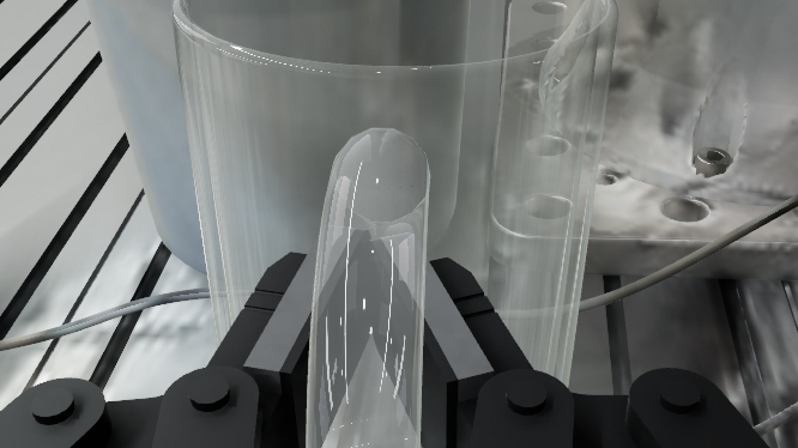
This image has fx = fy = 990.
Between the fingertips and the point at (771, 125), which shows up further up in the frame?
The point at (771, 125).
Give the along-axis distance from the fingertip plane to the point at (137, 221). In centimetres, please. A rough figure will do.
18 cm.
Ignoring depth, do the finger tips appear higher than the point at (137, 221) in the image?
Nope.
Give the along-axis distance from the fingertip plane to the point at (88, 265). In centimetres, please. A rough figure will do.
15 cm.
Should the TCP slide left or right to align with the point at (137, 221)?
Left.
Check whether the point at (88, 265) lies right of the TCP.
Nope.
